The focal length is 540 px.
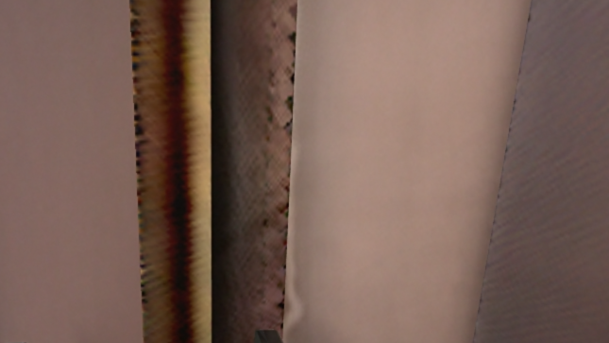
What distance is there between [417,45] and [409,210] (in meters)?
0.040

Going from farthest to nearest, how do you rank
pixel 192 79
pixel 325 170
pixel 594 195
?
pixel 325 170
pixel 192 79
pixel 594 195

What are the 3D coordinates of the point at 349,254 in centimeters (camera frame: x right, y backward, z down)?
(1.3, -16.5, 2.5)

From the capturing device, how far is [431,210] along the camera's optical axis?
14.3 cm

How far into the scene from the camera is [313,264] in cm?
17.8

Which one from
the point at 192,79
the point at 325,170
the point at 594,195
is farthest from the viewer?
the point at 325,170

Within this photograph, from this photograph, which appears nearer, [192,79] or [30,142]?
[192,79]

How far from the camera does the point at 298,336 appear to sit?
7.32 inches

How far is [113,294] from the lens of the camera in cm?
13.2

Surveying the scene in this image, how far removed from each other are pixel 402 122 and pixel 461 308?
4.8 cm

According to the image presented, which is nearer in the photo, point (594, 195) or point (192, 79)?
point (594, 195)

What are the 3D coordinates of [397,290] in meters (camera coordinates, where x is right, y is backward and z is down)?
(0.025, -0.152, 0.033)

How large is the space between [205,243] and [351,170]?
5.3 centimetres

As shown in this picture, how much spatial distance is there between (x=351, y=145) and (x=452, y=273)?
4.5cm

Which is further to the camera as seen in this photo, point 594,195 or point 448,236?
point 448,236

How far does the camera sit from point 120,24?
113 millimetres

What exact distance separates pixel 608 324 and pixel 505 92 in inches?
2.08

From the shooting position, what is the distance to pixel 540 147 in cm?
10.1

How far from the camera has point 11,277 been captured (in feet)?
0.823

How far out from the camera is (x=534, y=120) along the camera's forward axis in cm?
10.2

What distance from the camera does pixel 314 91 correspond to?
0.172 m

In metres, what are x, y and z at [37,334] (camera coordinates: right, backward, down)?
(-0.117, -0.215, 0.071)

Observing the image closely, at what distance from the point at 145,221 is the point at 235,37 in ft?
0.253
